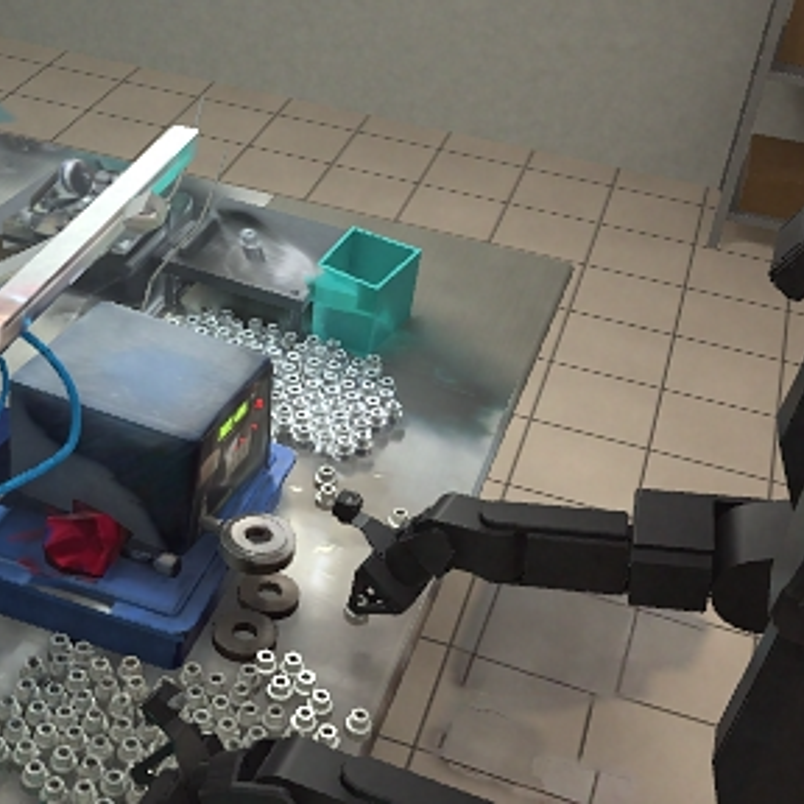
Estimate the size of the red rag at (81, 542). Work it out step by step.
Physical size ≈ 8.9 cm
Edges: (47, 518), (111, 563)
Size in the image = √((111 − 47)² + (563 − 518)²) = 78 px
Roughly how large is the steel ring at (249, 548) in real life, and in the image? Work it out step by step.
Physical size ≈ 8.6 cm
Edges: (220, 544), (295, 544)
Size in the image = 295 − 220 = 75 px
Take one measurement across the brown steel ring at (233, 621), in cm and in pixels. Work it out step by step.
Physical size ≈ 7.2 cm
Edges: (212, 636), (275, 636)
Size in the image = 275 − 212 = 63 px
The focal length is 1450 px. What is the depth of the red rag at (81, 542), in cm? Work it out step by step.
Depth = focal length × physical size / size in the image = 1450 × 8.9 / 78 = 165.4 cm
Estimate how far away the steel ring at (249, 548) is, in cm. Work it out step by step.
Depth = focal length × physical size / size in the image = 1450 × 8.6 / 75 = 166.3 cm
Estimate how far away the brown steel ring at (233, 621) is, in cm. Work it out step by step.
Depth = focal length × physical size / size in the image = 1450 × 7.2 / 63 = 165.7 cm
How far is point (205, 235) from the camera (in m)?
2.307
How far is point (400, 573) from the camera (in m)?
1.572
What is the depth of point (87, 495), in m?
1.699
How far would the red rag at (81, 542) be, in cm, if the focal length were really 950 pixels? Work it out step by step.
Depth = focal length × physical size / size in the image = 950 × 8.9 / 78 = 108.4 cm
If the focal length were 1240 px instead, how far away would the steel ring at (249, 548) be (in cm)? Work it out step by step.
Depth = focal length × physical size / size in the image = 1240 × 8.6 / 75 = 142.2 cm
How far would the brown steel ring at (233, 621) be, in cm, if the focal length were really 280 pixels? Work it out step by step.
Depth = focal length × physical size / size in the image = 280 × 7.2 / 63 = 32.0 cm
